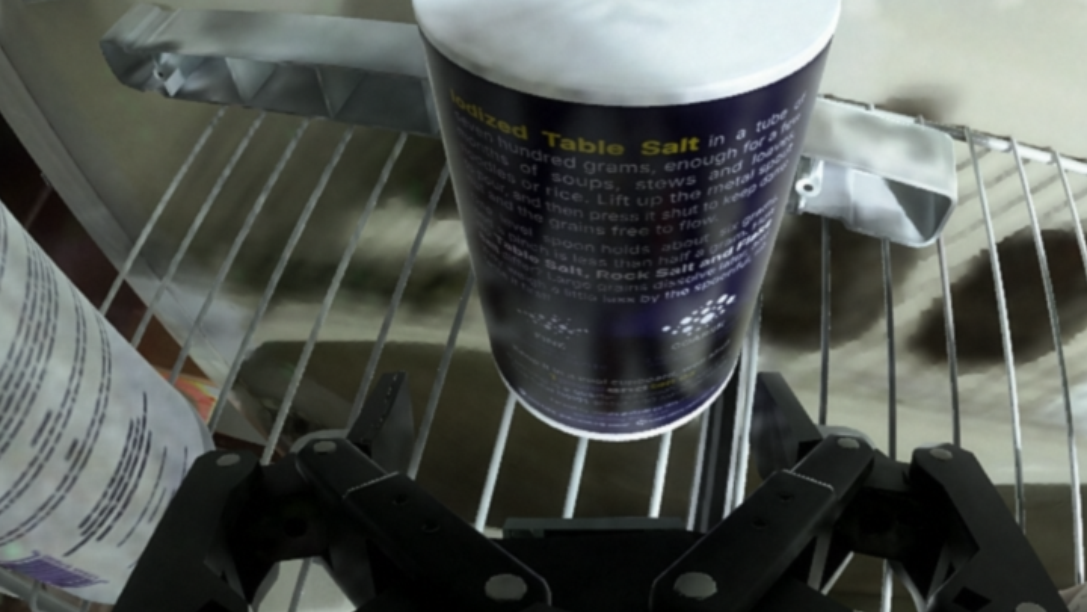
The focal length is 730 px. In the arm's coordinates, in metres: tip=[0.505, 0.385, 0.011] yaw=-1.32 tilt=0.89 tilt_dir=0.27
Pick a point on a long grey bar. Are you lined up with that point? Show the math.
Long grey bar: at (340, 79)
Going straight down, the gripper lands at: (580, 441)
Gap right in the picture: about -0.104 m
Gap up in the picture: about 0.163 m
Picture right, in the arm's axes = (cos(yaw), sin(yaw)) = (cos(-1.32), sin(-1.32)) = (0.248, -0.969)
Picture up, in the arm's axes = (-sin(yaw), cos(yaw)) = (0.969, 0.248)
Move = gap right * picture right + gap up * picture up = -0.104 * (0.248, -0.969) + 0.163 * (0.969, 0.248) = (0.132, 0.141) m
New position = tip + move = (0.505, 0.385) + (0.132, 0.141) = (0.637, 0.526) m
Distance to move = sqrt(0.132^2 + 0.141^2) = 0.193 m
Lined up (within 0.02 m)? 0.193 >= 0.02, so no
